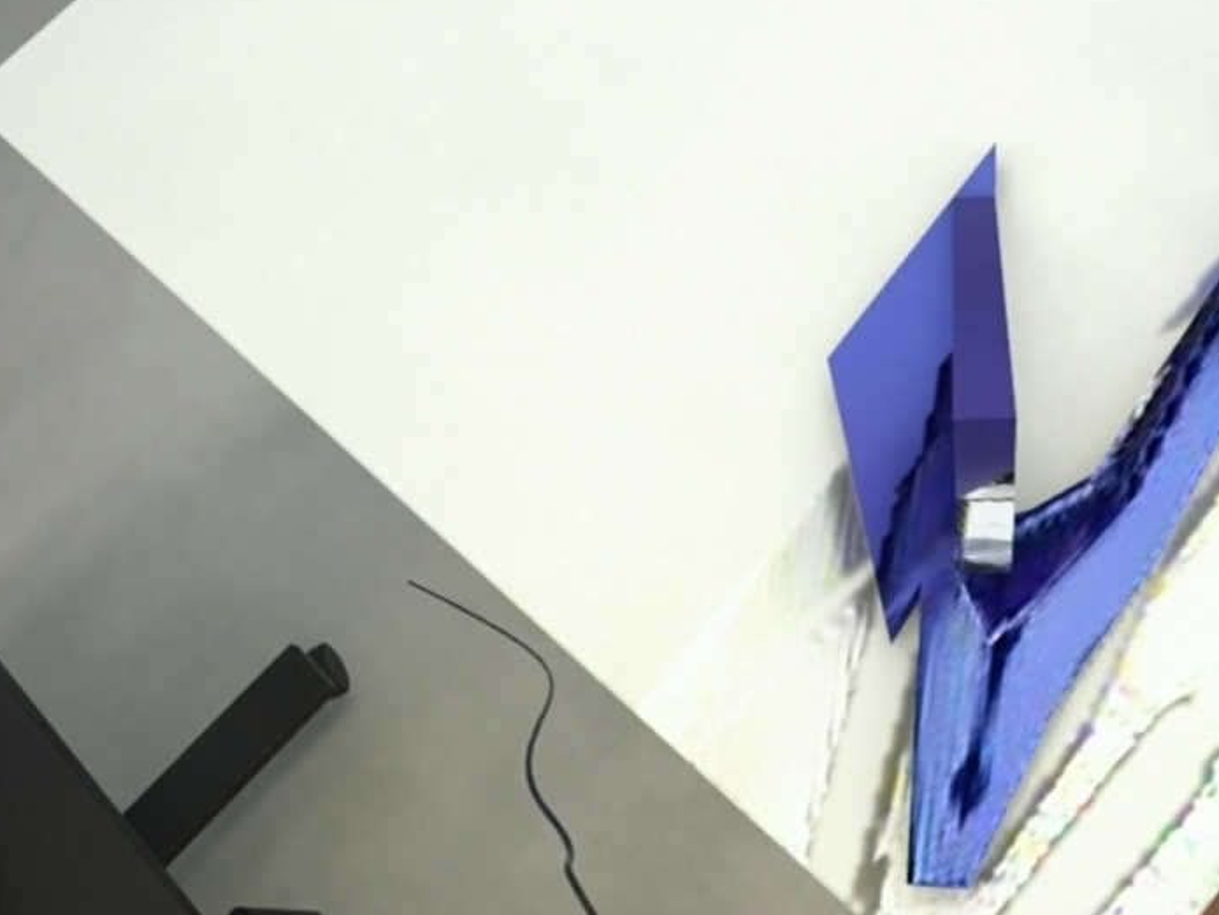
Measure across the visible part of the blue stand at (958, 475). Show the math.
Actual size ≈ 14.8 cm
Edges: (839, 414), (1148, 573)
Size in the image = √((1148 − 839)² + (573 − 414)²) = 348 px
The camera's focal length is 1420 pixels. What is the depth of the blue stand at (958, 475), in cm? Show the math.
Distance from the camera = focal length × actual size / size in the image = 1420 × 14.8 / 348 = 60.4 cm
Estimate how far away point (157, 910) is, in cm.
69.9
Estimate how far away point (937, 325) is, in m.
0.647
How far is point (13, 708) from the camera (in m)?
0.751
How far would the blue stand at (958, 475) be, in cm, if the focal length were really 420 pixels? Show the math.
Distance from the camera = focal length × actual size / size in the image = 420 × 14.8 / 348 = 17.9 cm
